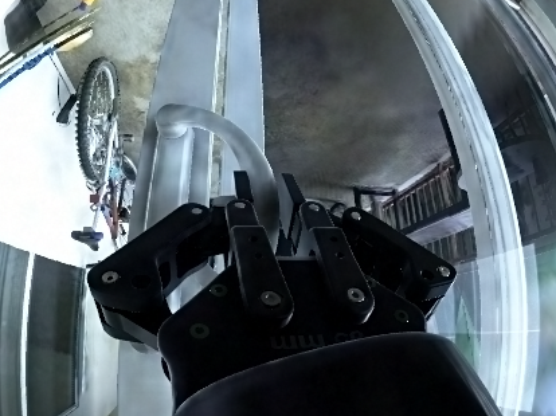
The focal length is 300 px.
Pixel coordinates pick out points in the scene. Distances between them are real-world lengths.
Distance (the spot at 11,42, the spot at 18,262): 103 centimeters
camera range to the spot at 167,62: 24 centimeters
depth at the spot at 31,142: 104 centimeters
